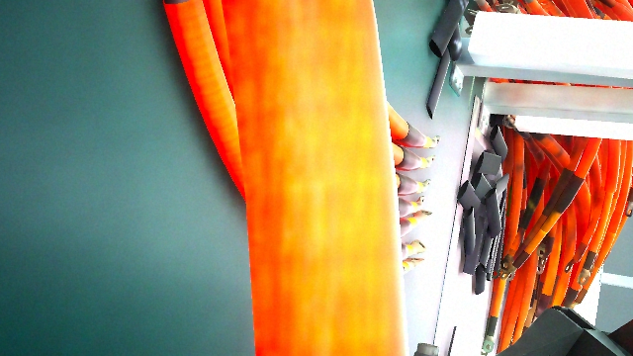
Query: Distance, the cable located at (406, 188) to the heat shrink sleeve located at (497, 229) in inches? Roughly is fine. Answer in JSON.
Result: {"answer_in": 13}
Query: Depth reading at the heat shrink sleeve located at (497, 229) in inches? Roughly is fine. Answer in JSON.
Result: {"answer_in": 37}
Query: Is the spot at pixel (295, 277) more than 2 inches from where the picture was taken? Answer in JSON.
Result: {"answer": true}
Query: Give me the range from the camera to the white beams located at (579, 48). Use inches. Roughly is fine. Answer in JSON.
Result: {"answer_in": 28}
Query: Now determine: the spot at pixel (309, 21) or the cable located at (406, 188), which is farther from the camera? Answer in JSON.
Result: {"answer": "cable located at (406, 188)"}
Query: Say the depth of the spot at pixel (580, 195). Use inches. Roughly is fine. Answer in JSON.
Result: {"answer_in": 43}
